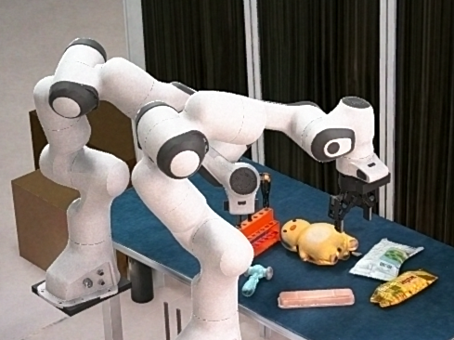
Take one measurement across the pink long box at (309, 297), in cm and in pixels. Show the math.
Actual size ≈ 19.0 cm
Endpoints: (279, 299), (352, 295)
Size in the image = √((352 - 279)² + (299 - 295)²) = 73 px
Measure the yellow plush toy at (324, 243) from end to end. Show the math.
Actual size ≈ 19.5 cm
Endpoints: (280, 233), (349, 250)
Size in the image = √((349 - 280)² + (250 - 233)²) = 71 px
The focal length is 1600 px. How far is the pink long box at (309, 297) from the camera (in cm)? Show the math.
Distance from the camera = focal length × actual size / size in the image = 1600 × 19.0 / 73 = 416.4 cm
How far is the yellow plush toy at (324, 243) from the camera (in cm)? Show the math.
Distance from the camera = focal length × actual size / size in the image = 1600 × 19.5 / 71 = 439.4 cm
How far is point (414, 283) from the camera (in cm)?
418.2
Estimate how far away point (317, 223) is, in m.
4.35
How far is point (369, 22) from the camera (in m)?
4.46
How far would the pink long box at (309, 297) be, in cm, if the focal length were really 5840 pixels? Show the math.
Distance from the camera = focal length × actual size / size in the image = 5840 × 19.0 / 73 = 1520.0 cm
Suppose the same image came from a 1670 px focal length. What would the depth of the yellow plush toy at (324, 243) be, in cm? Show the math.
Distance from the camera = focal length × actual size / size in the image = 1670 × 19.5 / 71 = 458.7 cm
